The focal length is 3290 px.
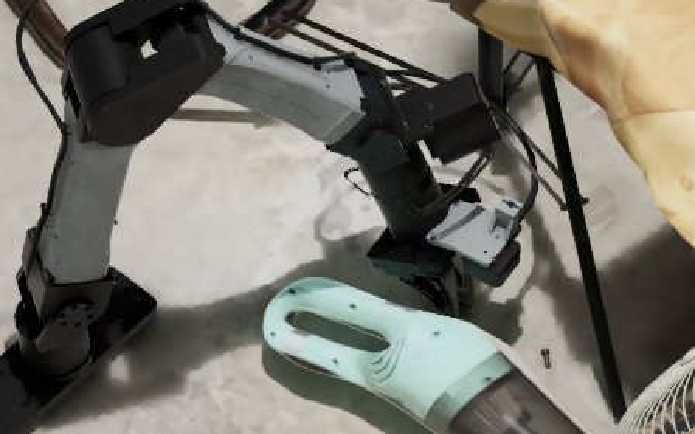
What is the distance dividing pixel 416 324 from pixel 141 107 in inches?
14.80

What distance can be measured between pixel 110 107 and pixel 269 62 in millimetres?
147

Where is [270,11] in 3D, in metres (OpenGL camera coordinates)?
(-0.070, 0.187, -2.995)

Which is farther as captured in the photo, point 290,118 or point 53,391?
point 53,391

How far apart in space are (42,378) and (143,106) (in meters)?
0.389

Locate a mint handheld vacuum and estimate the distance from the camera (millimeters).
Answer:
[480, 394], 2844 millimeters

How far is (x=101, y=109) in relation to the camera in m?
2.654

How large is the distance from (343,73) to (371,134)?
0.189 feet

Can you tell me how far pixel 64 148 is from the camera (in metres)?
2.746

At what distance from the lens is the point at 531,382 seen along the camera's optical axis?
287.0 cm

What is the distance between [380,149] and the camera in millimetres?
2823

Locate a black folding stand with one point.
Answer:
(497, 81)

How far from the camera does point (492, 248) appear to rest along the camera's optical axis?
2.889m

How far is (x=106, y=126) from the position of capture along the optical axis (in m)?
2.672

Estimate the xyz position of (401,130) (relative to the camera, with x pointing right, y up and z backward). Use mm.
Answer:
(46, 74, -2822)

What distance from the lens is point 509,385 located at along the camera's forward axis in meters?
2.852

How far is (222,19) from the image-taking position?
8.826 feet

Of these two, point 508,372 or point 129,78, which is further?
point 508,372
